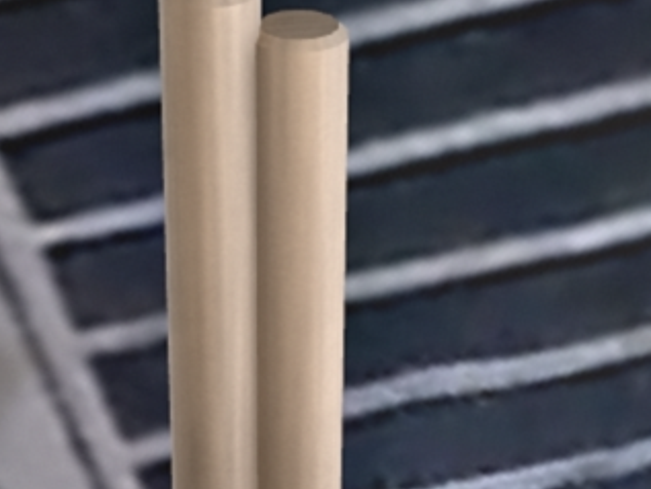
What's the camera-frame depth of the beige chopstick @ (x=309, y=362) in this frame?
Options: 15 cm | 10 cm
10 cm
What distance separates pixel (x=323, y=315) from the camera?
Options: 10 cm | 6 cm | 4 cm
10 cm
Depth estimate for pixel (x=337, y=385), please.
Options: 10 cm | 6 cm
10 cm
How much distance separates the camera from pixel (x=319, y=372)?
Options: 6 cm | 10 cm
10 cm
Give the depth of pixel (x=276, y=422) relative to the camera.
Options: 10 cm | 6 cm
10 cm
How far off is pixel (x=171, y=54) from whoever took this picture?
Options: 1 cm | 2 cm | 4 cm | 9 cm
9 cm
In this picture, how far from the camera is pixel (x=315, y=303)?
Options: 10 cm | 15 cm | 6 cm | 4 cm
10 cm
